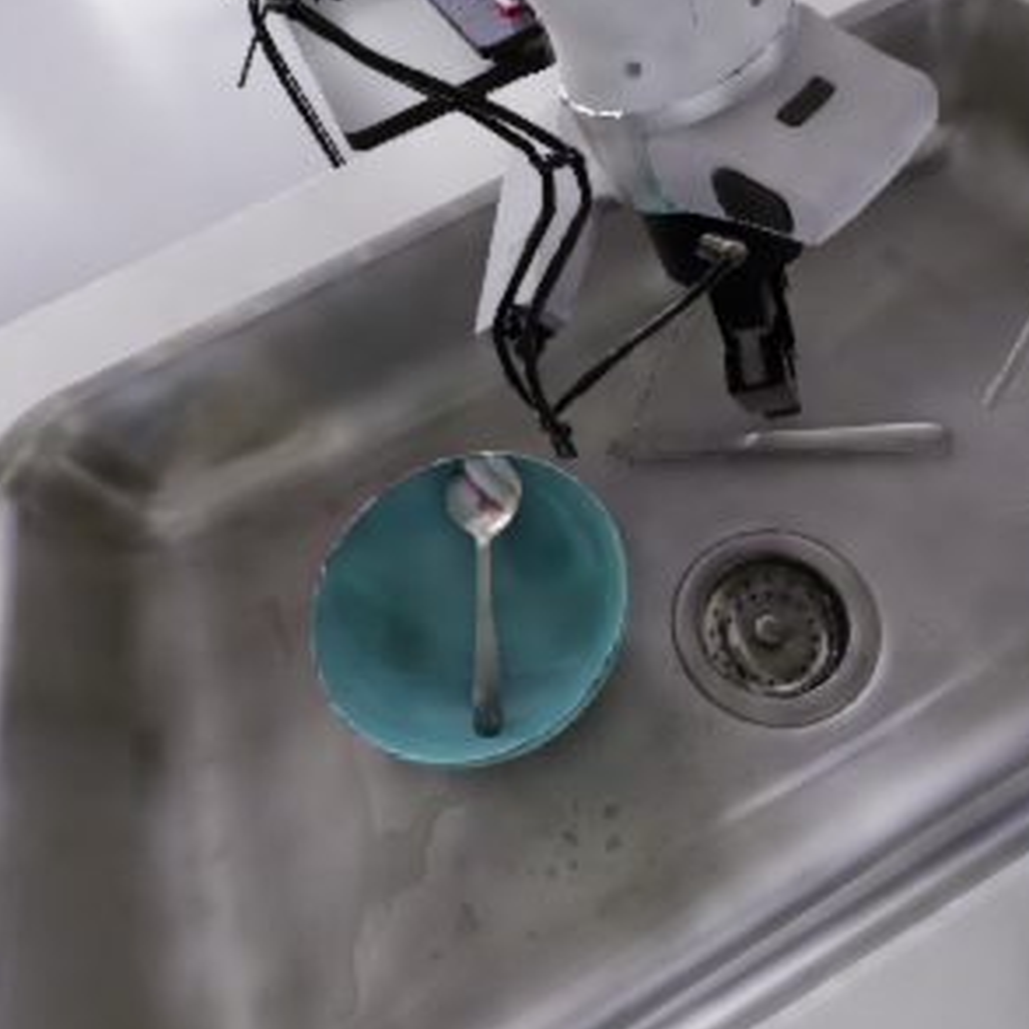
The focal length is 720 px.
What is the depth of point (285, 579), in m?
0.485
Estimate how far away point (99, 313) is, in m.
0.475
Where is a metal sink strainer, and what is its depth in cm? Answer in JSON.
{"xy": [775, 649], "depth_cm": 43.5}
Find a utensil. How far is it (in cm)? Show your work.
Position in the image: (908, 435)
Endpoints: (606, 447), (951, 438)
Size in pixels = √((951 - 606)² + (447 - 438)²) = 345 px
True size ≈ 21.9 cm
Distance = focal length × true size / size in pixels = 720 × 21.9 / 345 = 45.7 cm
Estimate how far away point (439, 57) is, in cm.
66.4
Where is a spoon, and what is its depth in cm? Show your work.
Position in the image: (484, 512)
Endpoints: (484, 455), (484, 738)
Size in pixels = 738 - 455 = 283 px
True size ≈ 15.6 cm
Distance = focal length × true size / size in pixels = 720 × 15.6 / 283 = 39.7 cm
